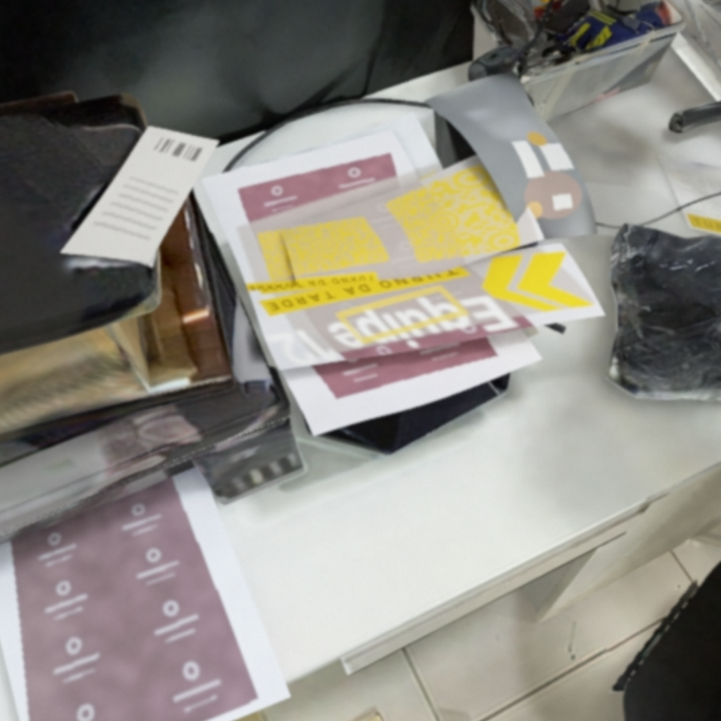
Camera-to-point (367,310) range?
About 0.697 m from the camera.

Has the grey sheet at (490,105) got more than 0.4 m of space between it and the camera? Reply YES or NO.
YES

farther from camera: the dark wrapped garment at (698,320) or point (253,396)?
I think the dark wrapped garment at (698,320).

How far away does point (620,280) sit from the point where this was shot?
It's roughly 0.859 m from the lens.

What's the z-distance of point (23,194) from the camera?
0.510 m, roughly.

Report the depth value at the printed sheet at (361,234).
That's 0.745 m.

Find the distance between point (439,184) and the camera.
It's 0.764 m away.

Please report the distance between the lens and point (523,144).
0.760 m or so.

